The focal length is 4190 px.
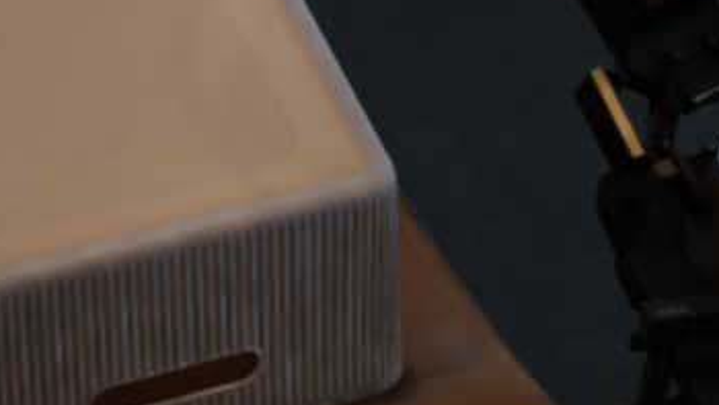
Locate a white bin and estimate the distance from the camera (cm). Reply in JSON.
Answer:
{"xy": [11, 23], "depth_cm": 234.9}

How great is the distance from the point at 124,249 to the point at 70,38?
0.168 m

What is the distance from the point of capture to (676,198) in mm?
2502

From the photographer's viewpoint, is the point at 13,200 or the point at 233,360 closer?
the point at 13,200

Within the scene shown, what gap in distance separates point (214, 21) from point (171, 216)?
0.505 ft

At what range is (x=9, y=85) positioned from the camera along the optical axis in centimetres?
231.5

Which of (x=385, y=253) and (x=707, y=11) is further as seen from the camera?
(x=707, y=11)

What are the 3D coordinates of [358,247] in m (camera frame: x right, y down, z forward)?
(-0.001, 0.025, 2.290)

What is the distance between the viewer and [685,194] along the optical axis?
2.438 meters

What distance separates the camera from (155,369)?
7.513ft

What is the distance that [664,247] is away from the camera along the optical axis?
2.472 meters

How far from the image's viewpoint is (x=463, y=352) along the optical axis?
7.903 ft

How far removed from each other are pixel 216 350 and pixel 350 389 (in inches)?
3.89

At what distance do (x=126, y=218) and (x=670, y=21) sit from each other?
399 millimetres

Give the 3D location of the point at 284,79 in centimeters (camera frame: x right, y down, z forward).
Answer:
(-4.2, -6.8, 232.6)

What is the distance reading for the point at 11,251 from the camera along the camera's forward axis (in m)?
2.229

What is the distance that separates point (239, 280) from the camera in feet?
7.447
